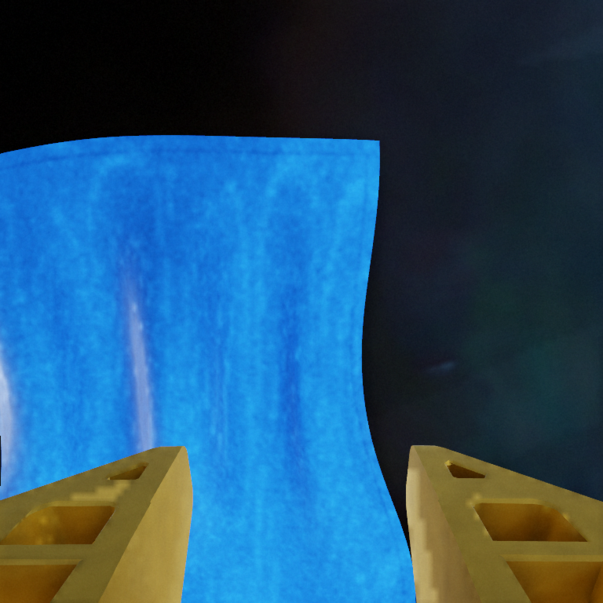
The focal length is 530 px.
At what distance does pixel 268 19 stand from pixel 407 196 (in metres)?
0.078

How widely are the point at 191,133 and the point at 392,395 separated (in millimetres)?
122

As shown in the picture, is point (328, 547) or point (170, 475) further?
point (328, 547)

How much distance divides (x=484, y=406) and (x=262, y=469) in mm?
88

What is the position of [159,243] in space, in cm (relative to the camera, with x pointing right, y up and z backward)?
(-5.1, 2.1, -19.3)

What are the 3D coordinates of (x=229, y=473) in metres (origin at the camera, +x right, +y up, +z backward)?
(-0.028, -0.067, -0.207)

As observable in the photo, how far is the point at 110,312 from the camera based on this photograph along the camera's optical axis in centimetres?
19.9

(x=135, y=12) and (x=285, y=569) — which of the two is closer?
(x=135, y=12)

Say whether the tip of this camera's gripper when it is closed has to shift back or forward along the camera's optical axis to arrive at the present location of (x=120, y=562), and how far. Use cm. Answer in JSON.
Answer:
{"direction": "back", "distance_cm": 3.6}

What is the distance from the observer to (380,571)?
0.214 meters

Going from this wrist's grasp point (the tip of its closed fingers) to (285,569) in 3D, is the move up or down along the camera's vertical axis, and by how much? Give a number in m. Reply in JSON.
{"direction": "down", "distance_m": 0.080}

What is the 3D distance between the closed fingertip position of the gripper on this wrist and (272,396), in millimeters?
109

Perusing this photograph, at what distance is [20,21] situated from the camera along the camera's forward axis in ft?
0.617

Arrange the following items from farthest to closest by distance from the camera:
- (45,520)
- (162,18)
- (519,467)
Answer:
1. (519,467)
2. (162,18)
3. (45,520)

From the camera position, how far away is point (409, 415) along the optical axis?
20.5 cm

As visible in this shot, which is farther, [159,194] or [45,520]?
[159,194]

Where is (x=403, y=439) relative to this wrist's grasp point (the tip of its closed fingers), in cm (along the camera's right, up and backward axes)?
(4.0, -2.5, -11.3)

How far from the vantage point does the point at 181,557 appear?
0.088 meters

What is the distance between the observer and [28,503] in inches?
2.75

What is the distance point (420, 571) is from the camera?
8.3cm

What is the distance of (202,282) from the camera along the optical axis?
194 millimetres

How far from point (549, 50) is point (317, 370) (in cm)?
13.7

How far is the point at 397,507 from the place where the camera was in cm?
21.2

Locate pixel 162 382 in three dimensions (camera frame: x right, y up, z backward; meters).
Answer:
(-0.051, -0.030, -0.197)

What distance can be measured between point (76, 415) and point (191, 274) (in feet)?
0.235

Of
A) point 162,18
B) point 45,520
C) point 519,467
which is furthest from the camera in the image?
point 519,467

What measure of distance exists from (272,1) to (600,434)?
0.199 metres
